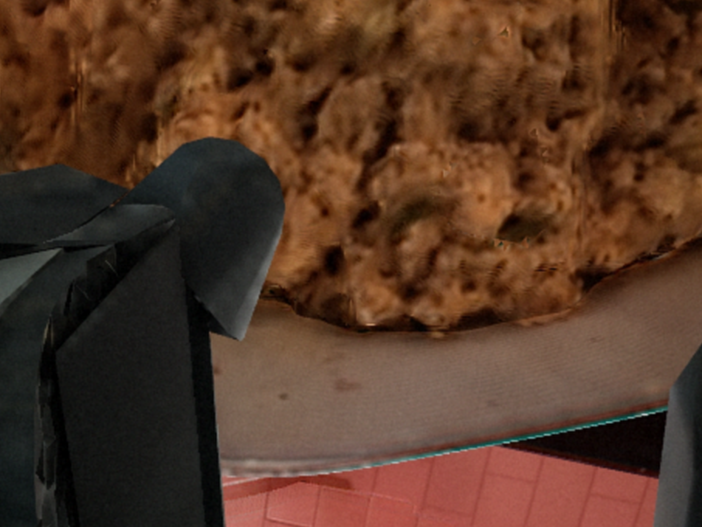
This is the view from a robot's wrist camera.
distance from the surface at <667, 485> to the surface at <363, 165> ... 10.5 centimetres
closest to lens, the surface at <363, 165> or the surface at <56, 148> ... the surface at <363, 165>
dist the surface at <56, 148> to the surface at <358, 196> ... 8.5 centimetres
